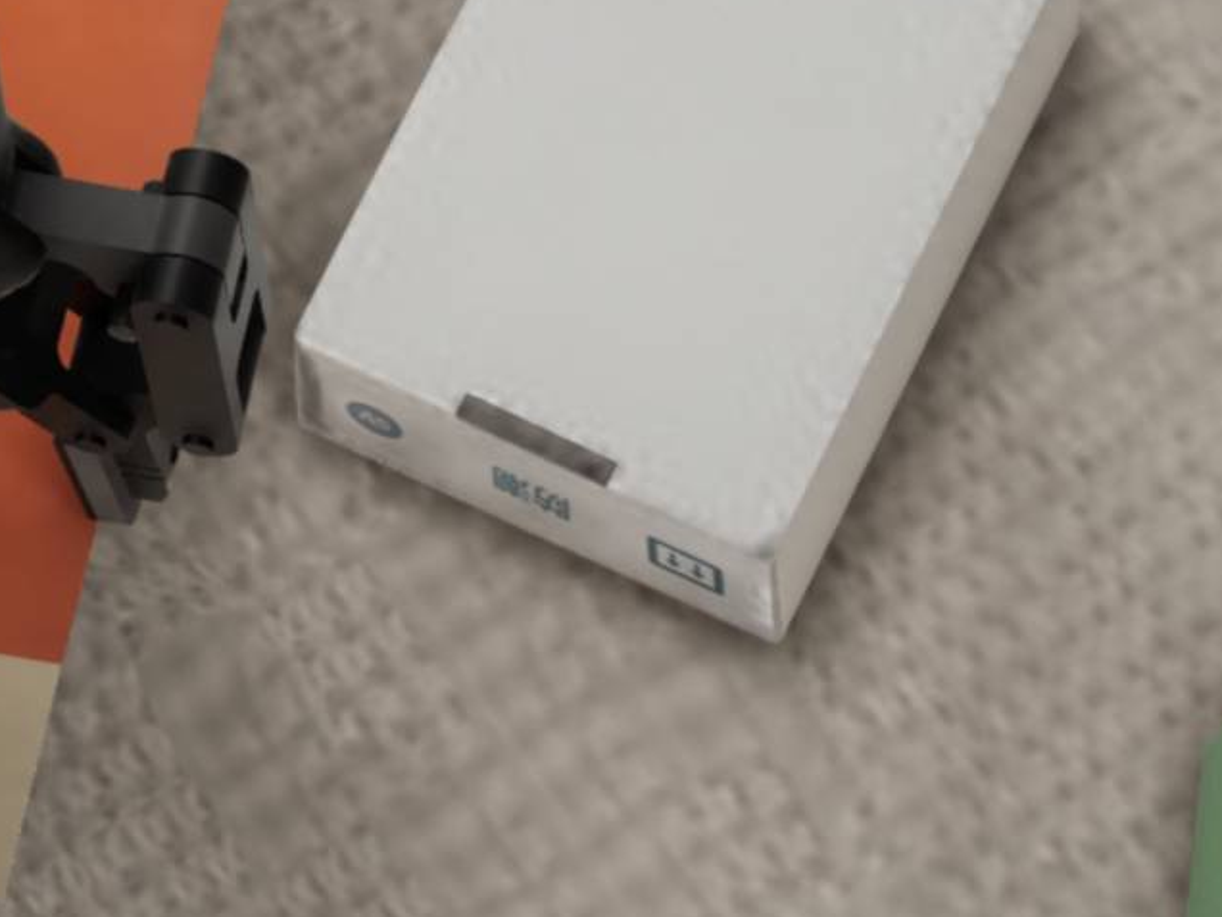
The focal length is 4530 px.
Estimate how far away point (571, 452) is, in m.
0.751
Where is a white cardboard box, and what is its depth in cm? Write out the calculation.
Location: (652, 373)
Endpoints: (440, 49), (948, 297)
Span in pixels = √((948 - 440)² + (297 - 49)²) = 565 px
Real span ≈ 9.8 cm
Distance = focal length × real span / span in pixels = 4530 × 9.8 / 565 = 78.6 cm
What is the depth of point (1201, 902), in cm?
75.1
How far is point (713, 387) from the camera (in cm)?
75.5
